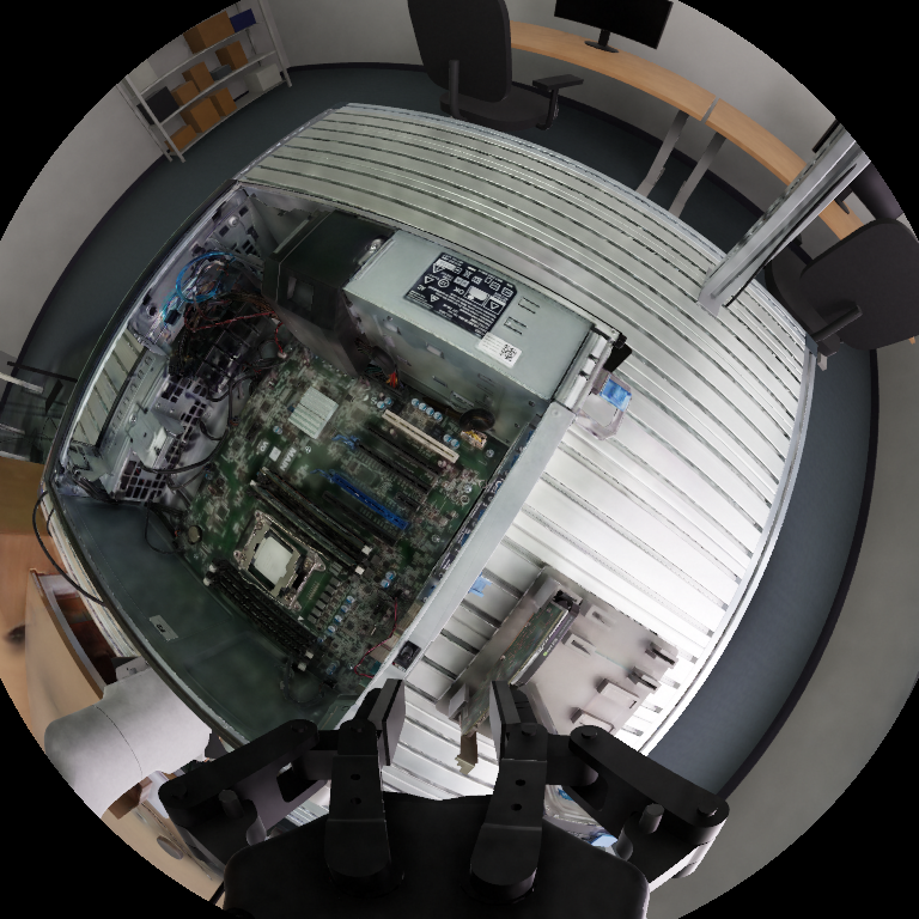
Operator: How do I reposition the tool tip sideways and up or down so it's aimed at the silver cpu at <269, 548>? Measure in metres.
Robot: Left by 0.195 meters, up by 0.036 meters
Operator: Could you tell me how far to the left or right the ram stick at <297, 498> is from the fingers? Measure in metres.
Robot: Left by 0.151 meters
Operator: What's the approach-axis offset to the ram stick at <297, 498> from the fingertips? Measure in metres.
Robot: About 0.179 meters
Operator: In the direction the gripper is pointing, how far off is the silver cpu at <269, 548>? Measure in metres.
Robot: About 0.199 meters
Operator: Is point <546, 480> leftward or rightward of the gripper?
Robot: Right
Operator: how far is the hand from point <491, 286> at the finger tips
Measure in metres.
Robot: About 0.241 meters
Operator: How far is point <204, 395> from the end effector fingertips? Measure in metres.
Robot: About 0.444 meters
